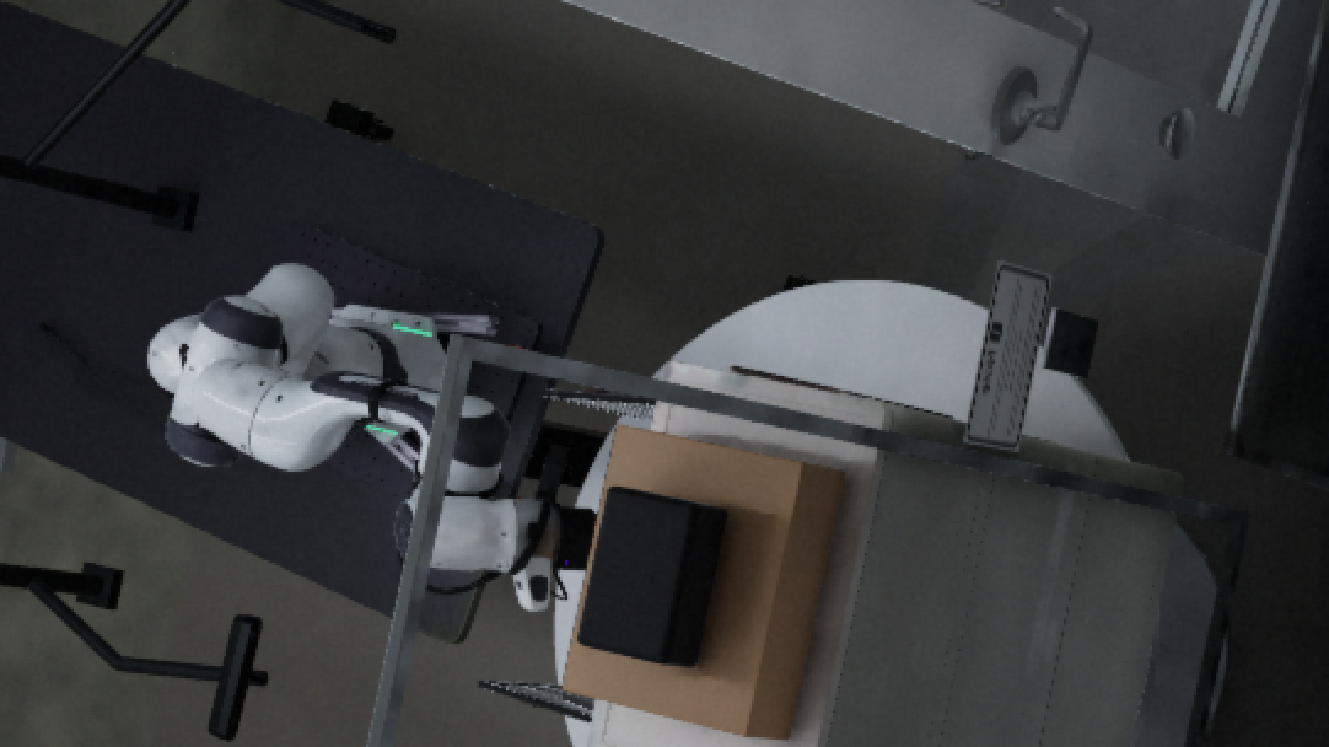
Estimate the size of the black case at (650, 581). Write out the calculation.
True size: about 18.1 cm
Edge pixels: (635, 658), (668, 496)
Size in pixels = sqrt((668 - 635)^2 + (658 - 496)^2) = 165 px
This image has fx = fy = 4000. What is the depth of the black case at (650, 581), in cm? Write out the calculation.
Depth = focal length * true size / size in pixels = 4000 * 18.1 / 165 = 438.8 cm
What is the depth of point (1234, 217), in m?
5.669
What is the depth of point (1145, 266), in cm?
599.8
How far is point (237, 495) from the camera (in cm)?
582.6
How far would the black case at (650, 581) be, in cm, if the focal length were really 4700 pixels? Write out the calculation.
Depth = focal length * true size / size in pixels = 4700 * 18.1 / 165 = 515.6 cm
